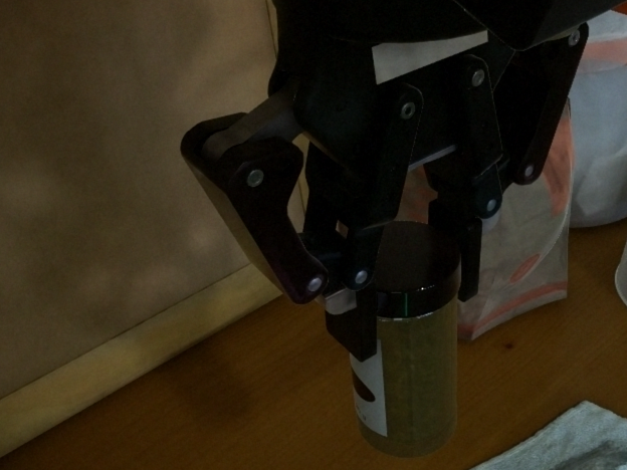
Say how far the spot at pixel (208,396) is from the spice jar at pixel (400,388). Measure in mm.
=> It's about 311 mm.
How far is the spot at pixel (153,344) from where the picture was taken (mm)?
=> The depth is 586 mm.
How distant is the spot at pixel (308,310) from the spot at pixel (429,270) (mm)?
=> They're about 380 mm apart.
What depth does the camera see the spice jar at pixel (400,388) at (mm)?
=> The depth is 281 mm.
